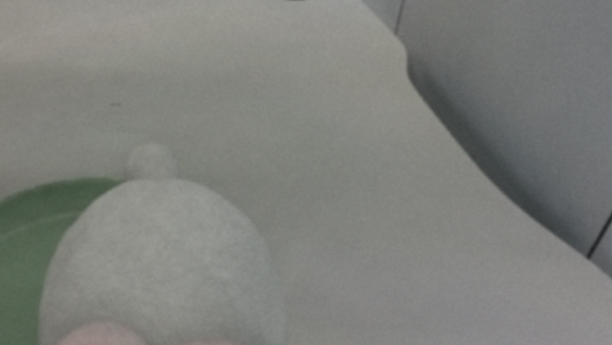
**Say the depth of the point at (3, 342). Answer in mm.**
337 mm.

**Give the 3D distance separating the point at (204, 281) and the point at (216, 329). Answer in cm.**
1.3 cm.

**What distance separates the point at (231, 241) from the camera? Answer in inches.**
6.7 in.

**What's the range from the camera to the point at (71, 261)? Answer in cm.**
15.8 cm.

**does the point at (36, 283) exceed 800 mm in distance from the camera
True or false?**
False.

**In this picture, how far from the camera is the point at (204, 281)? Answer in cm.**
15.1 cm.

